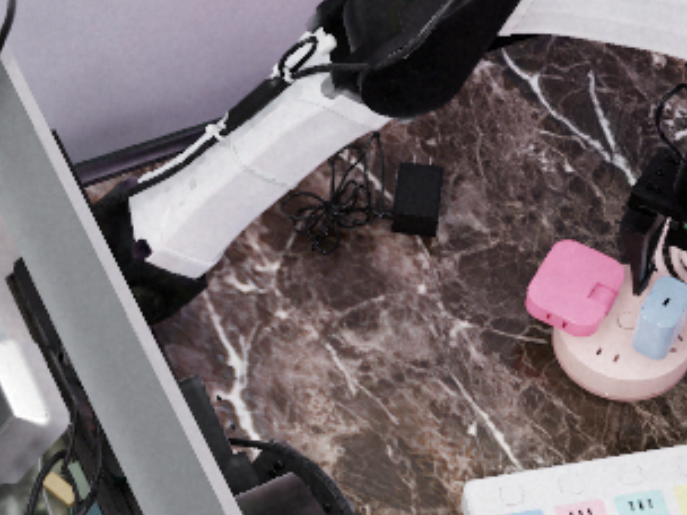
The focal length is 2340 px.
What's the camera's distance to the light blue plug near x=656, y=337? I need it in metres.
1.64 m
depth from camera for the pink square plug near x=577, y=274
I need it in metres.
1.68 m
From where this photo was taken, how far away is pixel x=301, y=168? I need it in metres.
1.47 m
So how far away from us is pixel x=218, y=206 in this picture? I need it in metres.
1.49 m
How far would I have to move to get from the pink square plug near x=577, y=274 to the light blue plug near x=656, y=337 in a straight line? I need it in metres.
0.08 m
